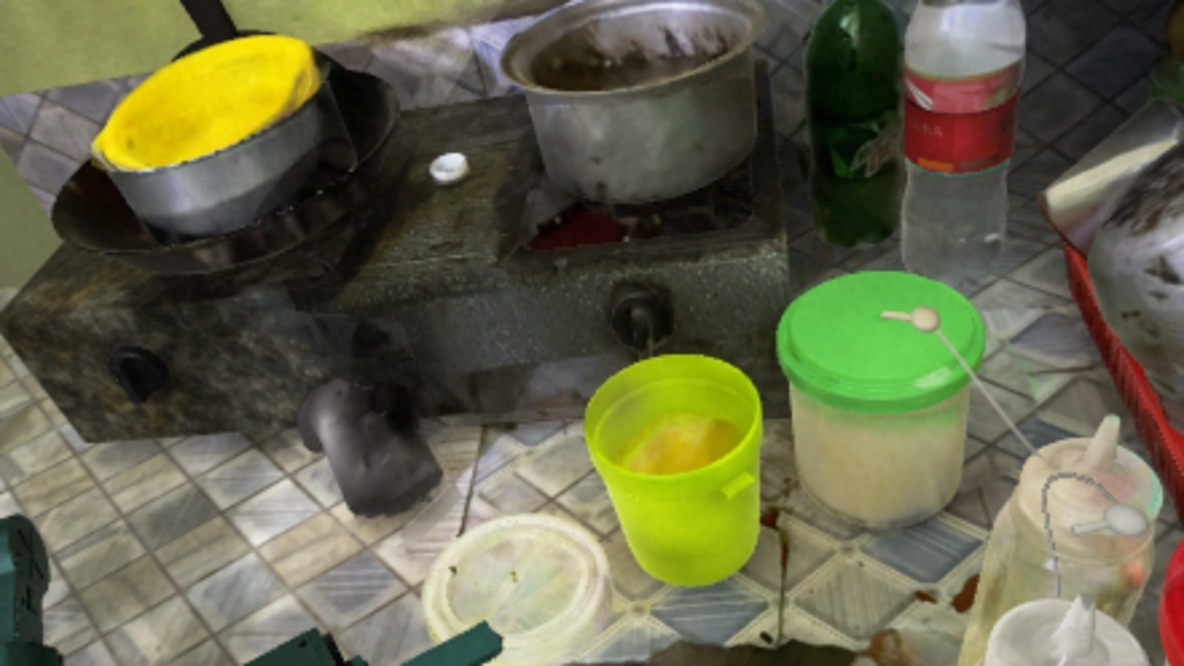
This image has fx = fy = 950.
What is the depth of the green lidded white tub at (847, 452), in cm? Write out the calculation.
Actual span ≈ 11.9 cm
Edges: (795, 453), (963, 453)
Span in the image = 963 − 795 = 168 px
Distance = focal length × actual span / span in the image = 950 × 11.9 / 168 = 67.3 cm
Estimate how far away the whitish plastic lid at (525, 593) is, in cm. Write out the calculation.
Actual span ≈ 12.4 cm
Edges: (427, 626), (609, 566)
Span in the image = √((609 − 427)² + (626 − 566)²) = 192 px
Distance = focal length × actual span / span in the image = 950 × 12.4 / 192 = 61.4 cm
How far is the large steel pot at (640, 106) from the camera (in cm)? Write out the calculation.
Actual span ≈ 17.6 cm
Edges: (531, 114), (754, 70)
Span in the image = √((754 − 531)² + (114 − 70)²) = 227 px
Distance = focal length × actual span / span in the image = 950 × 17.6 / 227 = 73.7 cm
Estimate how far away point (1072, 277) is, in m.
0.827
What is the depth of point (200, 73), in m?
0.878
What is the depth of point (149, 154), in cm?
83.1
